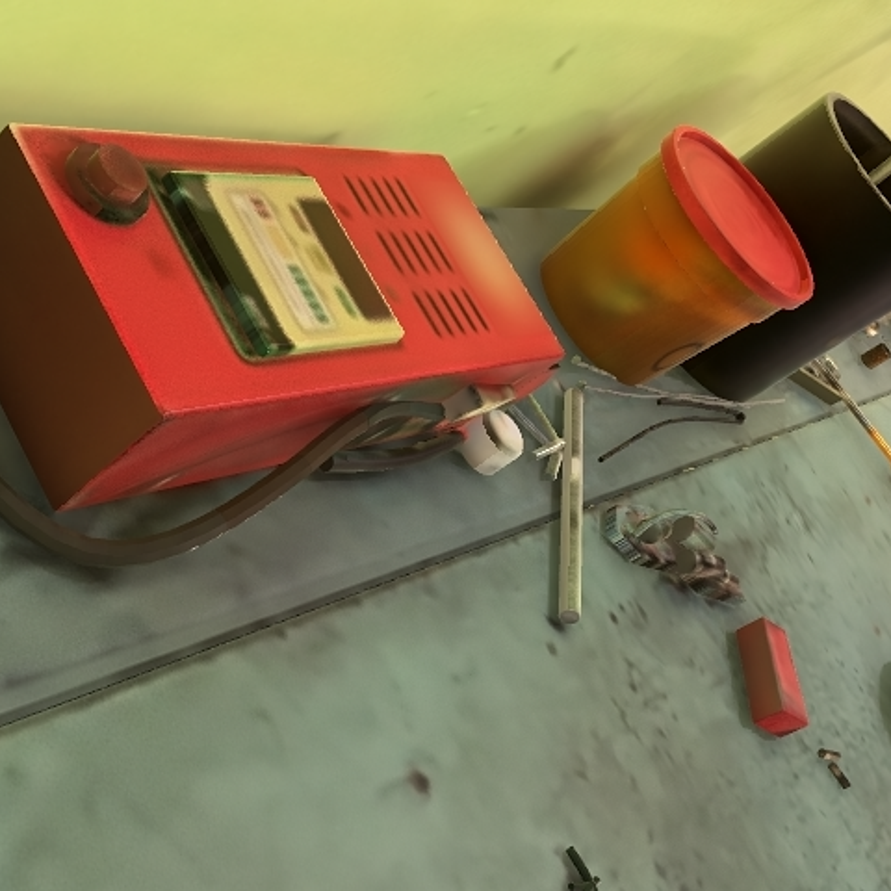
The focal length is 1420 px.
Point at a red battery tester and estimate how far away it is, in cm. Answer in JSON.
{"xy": [58, 281], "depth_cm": 40.8}
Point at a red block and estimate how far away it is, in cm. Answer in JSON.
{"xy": [774, 676], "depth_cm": 63.9}
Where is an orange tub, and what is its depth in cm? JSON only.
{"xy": [645, 314], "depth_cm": 69.9}
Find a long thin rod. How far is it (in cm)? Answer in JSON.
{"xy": [568, 537], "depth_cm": 60.2}
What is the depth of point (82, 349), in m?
0.405
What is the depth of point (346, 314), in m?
0.472
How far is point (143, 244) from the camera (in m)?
0.426
